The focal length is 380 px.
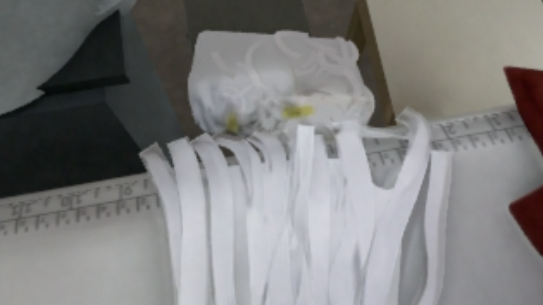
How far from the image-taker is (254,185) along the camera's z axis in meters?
0.19

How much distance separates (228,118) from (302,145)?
305mm

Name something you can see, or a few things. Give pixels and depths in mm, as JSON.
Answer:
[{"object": "loose white strip", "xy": [305, 149], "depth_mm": 192}]

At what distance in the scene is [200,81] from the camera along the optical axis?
51.5 cm

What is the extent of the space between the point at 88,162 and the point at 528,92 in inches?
11.46

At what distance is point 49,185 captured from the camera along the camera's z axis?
307mm

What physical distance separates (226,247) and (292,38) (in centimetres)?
43.0

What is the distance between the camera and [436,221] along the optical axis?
0.624 ft

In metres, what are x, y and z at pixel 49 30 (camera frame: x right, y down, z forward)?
(-0.117, -0.063, 0.210)

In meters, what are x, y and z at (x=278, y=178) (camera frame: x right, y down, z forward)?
(0.003, 0.014, 0.189)

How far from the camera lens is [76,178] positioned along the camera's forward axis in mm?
305

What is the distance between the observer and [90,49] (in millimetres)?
228

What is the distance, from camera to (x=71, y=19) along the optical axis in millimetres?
218

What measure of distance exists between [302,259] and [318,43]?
42.1 centimetres

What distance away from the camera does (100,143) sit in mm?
265
